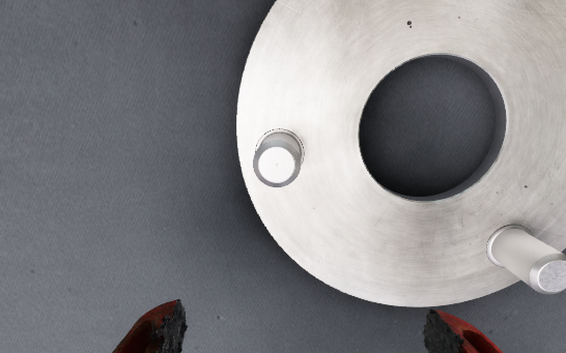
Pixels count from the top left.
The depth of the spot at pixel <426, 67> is 0.14 m.
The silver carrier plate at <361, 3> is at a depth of 0.13 m.
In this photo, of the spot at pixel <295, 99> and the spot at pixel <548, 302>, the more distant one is the spot at pixel <548, 302>.
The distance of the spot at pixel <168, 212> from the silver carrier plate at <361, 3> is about 0.10 m.
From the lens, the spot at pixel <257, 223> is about 0.15 m away.
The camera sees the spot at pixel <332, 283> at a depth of 0.15 m.
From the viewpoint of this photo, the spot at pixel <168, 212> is 0.15 m away.
